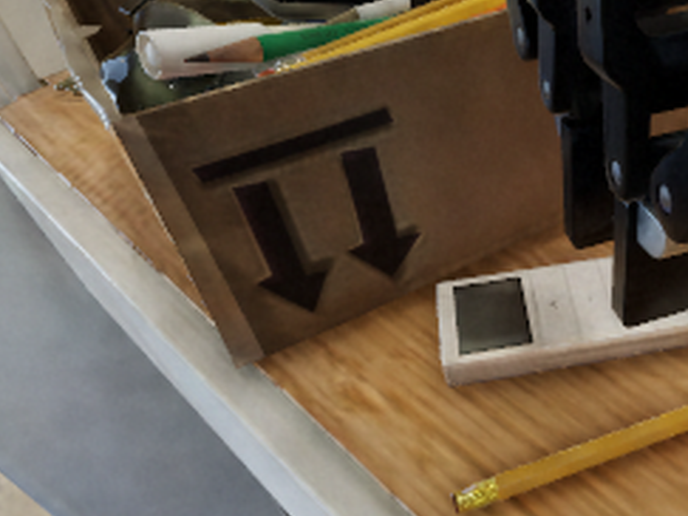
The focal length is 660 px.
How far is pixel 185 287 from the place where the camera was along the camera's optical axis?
12.63 inches

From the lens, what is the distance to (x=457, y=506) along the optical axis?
0.199 meters

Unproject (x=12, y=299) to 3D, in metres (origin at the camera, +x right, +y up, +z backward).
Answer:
(-0.203, -0.029, -0.559)

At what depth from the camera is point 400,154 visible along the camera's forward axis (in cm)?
23.6

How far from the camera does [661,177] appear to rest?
0.097 meters

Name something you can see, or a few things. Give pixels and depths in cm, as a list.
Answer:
- yellow pencil [610, 446]: 19.4 cm

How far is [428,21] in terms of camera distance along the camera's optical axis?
10.51 inches

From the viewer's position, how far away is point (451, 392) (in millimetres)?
239

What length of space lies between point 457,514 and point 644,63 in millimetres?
154

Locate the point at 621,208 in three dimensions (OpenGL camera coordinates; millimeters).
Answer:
(58, 10, -125)

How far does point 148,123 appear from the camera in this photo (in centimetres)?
20.8

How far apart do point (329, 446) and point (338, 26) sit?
6.50 inches

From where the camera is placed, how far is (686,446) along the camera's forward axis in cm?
19.3
